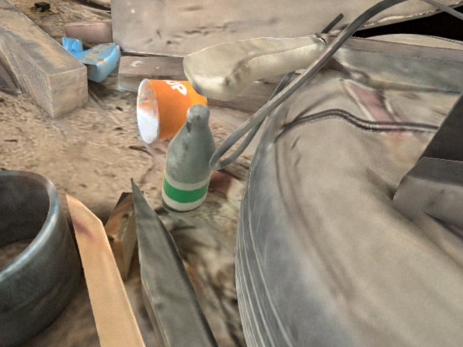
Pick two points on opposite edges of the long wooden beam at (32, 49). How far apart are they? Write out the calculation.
True size ~ 8.5 cm
Opposite edges: (12, 71), (48, 34)
Size in the image = sqrt((48 - 12)**2 + (71 - 34)**2) = 52 px
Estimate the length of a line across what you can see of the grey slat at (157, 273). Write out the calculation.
True size ~ 4.0 cm
Opposite edges: (141, 280), (183, 263)
Size in the image = sqrt((183 - 141)**2 + (280 - 263)**2) = 45 px
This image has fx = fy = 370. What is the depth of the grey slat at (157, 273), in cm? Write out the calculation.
Depth = focal length * true size / size in the image = 370 * 4.0 / 45 = 32.9 cm
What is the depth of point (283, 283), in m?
0.247
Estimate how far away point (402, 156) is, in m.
0.296
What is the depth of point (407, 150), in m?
0.301
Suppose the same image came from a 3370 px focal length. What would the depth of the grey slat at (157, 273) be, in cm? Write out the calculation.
Depth = focal length * true size / size in the image = 3370 * 4.0 / 45 = 299.6 cm
